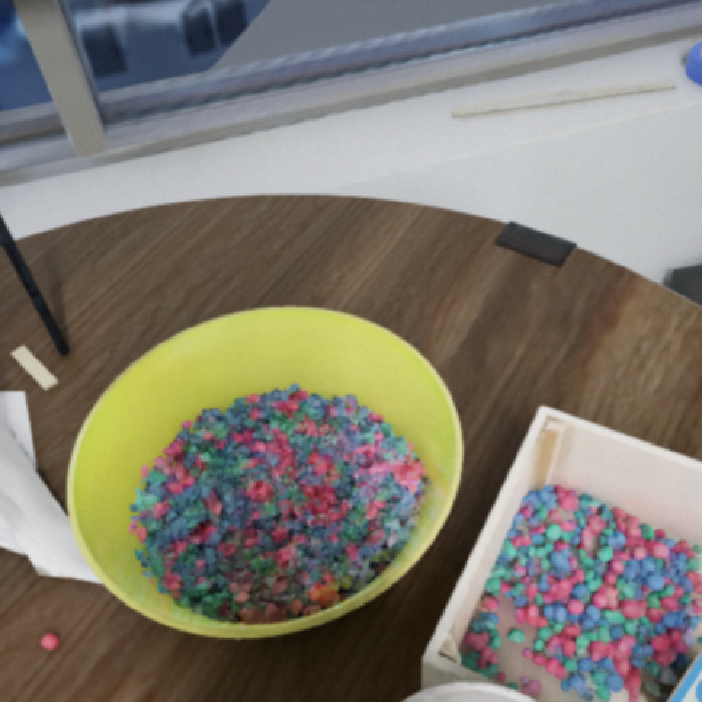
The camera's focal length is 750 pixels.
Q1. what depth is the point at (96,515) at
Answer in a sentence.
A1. The depth of the point at (96,515) is 13.1 in.

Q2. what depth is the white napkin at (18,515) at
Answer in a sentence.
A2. The depth of the white napkin at (18,515) is 14.4 in.

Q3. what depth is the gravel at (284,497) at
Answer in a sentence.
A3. The depth of the gravel at (284,497) is 14.3 in.

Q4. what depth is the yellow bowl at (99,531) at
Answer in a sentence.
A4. The depth of the yellow bowl at (99,531) is 12.9 in.

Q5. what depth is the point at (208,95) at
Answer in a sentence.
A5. The depth of the point at (208,95) is 40.4 in.

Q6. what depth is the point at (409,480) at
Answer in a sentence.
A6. The depth of the point at (409,480) is 13.7 in.

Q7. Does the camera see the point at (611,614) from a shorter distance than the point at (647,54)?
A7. Yes.

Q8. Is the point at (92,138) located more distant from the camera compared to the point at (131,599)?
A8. Yes.

